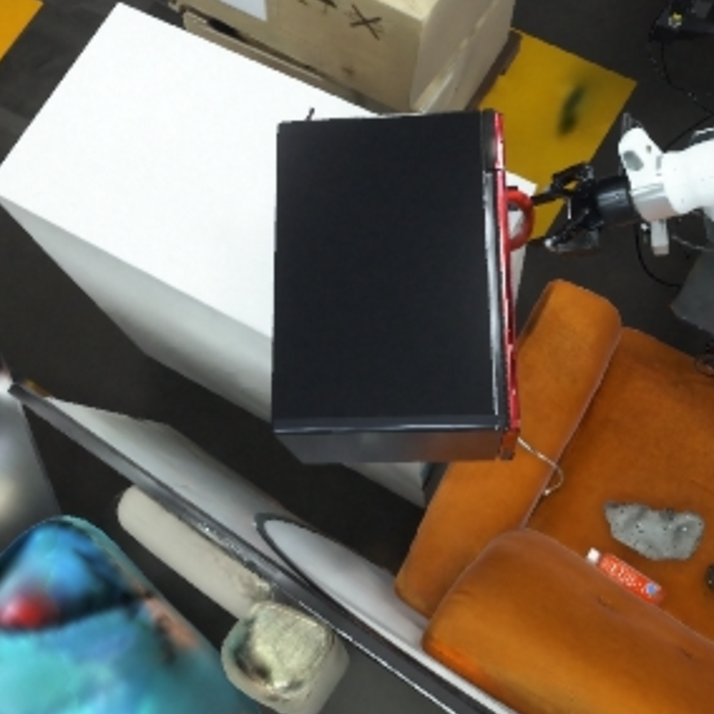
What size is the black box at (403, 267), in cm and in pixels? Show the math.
True size: about 51.4 cm
Endpoints: (403, 113), (403, 461)
Apparent size = 461 - 113 = 348 px
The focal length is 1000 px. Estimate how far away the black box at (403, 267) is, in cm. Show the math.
Distance = focal length * true size / apparent size = 1000 * 51.4 / 348 = 147.7 cm
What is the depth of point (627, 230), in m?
2.80
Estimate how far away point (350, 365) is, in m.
1.37
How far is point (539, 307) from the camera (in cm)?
216.5
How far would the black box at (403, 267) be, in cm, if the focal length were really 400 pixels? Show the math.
Distance = focal length * true size / apparent size = 400 * 51.4 / 348 = 59.1 cm
